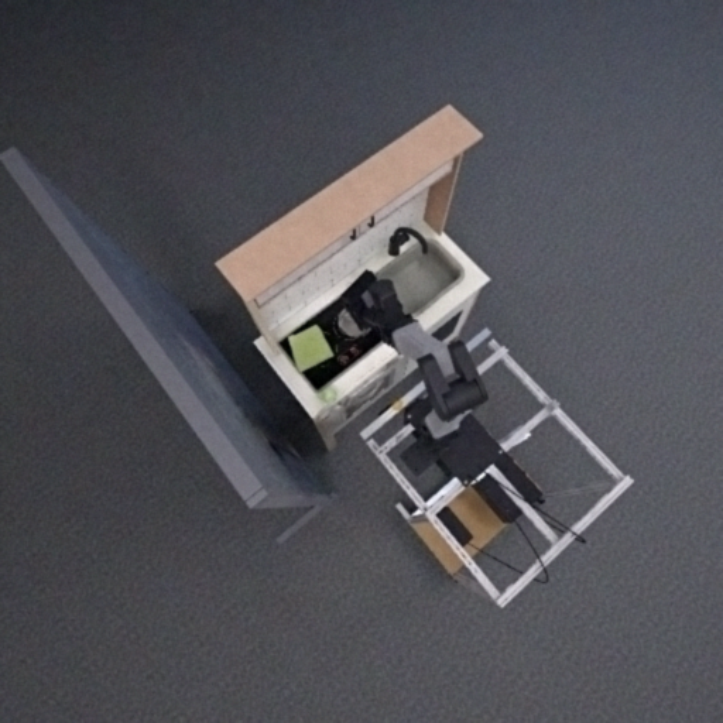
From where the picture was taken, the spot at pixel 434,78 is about 256 cm away.
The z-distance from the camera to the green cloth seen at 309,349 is 138 cm.
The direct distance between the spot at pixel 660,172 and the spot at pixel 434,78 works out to 119 cm.
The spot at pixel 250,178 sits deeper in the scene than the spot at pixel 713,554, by 53 cm.
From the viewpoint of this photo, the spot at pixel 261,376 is 208 cm away.
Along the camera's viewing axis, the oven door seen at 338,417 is 156 cm out.
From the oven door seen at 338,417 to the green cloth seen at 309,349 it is 28 cm.
